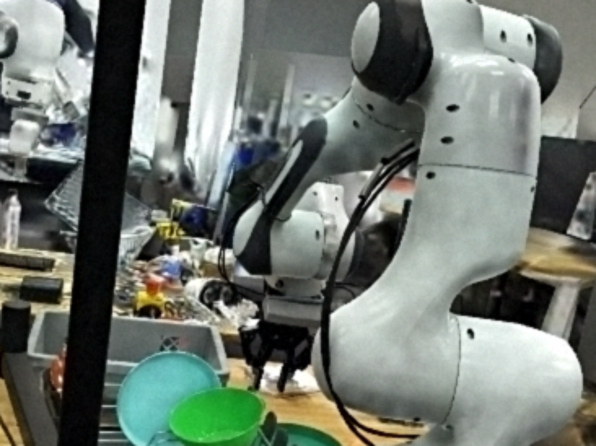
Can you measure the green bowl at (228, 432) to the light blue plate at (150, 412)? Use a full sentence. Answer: The real-world distance between the green bowl at (228, 432) and the light blue plate at (150, 412) is approximately 13.7 centimetres.
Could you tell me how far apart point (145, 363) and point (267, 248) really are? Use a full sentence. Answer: The 3D distance between point (145, 363) and point (267, 248) comes to 40.1 centimetres.
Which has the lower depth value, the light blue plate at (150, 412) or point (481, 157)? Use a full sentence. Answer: For the light blue plate at (150, 412) versus point (481, 157), closer to the camera is point (481, 157).
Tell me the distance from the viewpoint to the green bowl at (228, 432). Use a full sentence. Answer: The green bowl at (228, 432) lies at roughly 145.4 centimetres from the camera.
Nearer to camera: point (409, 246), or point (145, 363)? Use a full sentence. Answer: Comparing point (409, 246) and point (145, 363), the smaller distance from the camera belongs to point (409, 246).
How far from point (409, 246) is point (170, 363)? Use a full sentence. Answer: distance from point (170, 363) to point (409, 246) is roughly 72.9 centimetres
